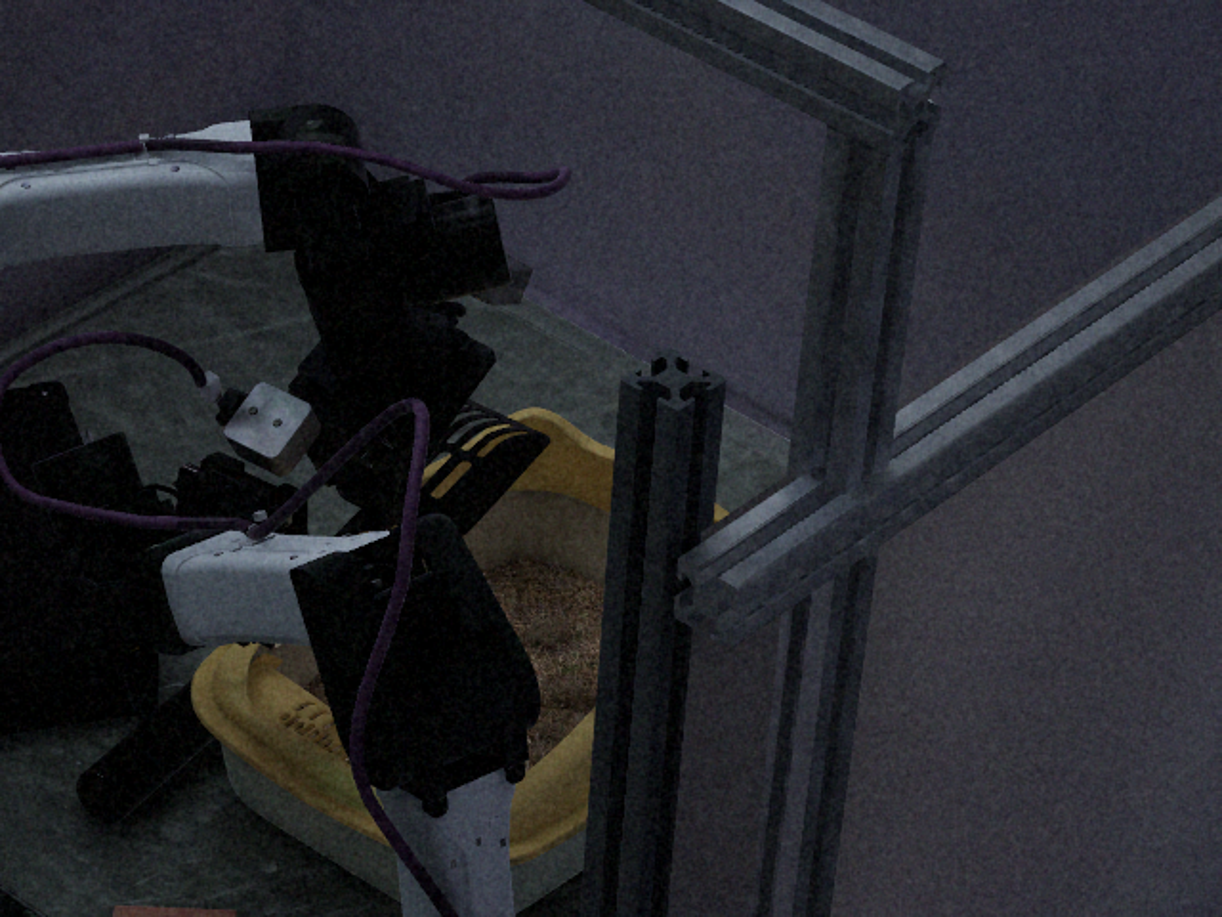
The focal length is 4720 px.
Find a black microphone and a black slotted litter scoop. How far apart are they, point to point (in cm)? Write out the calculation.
Black microphone: at (144, 753), depth ~ 299.0 cm
Black slotted litter scoop: at (484, 474), depth ~ 294.8 cm
Difference across the image ~ 27.9 cm
Depth difference = 299.0 - 294.8 = 4.2 cm
Straight-line distance = sqrt(difference across the image**2 + depth difference**2) = sqrt(27.9**2 + 4.2**2) = 28.2 cm
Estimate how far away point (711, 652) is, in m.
1.879
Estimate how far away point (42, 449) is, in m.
3.205
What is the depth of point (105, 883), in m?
2.944
